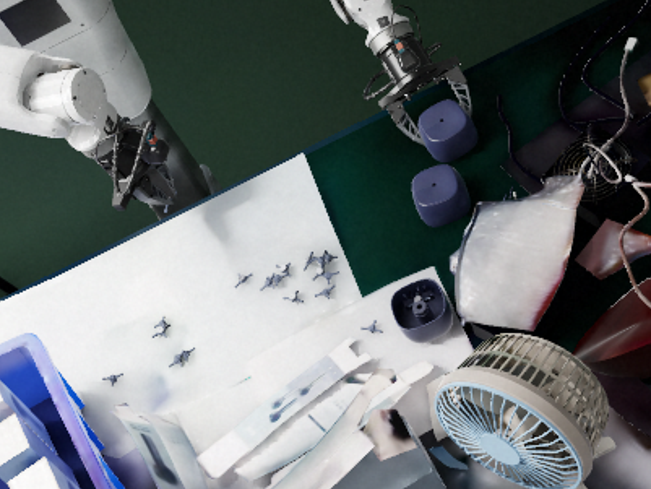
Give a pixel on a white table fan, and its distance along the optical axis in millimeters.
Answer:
[508,395], 2555 millimeters

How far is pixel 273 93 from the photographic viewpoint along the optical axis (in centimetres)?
435.5

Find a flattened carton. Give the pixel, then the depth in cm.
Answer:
(312, 486), 271.4 cm

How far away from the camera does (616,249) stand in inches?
111.60

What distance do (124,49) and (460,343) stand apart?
0.72 metres

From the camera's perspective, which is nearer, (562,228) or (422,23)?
(562,228)

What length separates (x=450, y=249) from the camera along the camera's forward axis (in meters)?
3.03

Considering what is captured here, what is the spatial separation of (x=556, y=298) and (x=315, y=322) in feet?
1.35

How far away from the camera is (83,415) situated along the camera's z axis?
3105mm

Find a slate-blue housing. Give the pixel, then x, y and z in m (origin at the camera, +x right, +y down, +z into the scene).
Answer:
(437,130), at (0.183, -0.186, 3.085)

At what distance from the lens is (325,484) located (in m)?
2.70

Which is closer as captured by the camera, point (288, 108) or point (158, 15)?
point (288, 108)

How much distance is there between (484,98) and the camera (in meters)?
3.17

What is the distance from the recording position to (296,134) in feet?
13.99

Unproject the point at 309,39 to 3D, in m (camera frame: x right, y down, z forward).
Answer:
(-0.038, -0.477, 4.406)

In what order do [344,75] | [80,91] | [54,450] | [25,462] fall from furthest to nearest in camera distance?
[344,75], [54,450], [25,462], [80,91]

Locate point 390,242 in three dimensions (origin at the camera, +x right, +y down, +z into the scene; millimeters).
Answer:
(106, -3, 3077)

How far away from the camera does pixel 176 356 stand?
309.0 centimetres

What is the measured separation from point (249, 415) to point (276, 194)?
42.9 cm

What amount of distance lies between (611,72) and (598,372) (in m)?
0.57
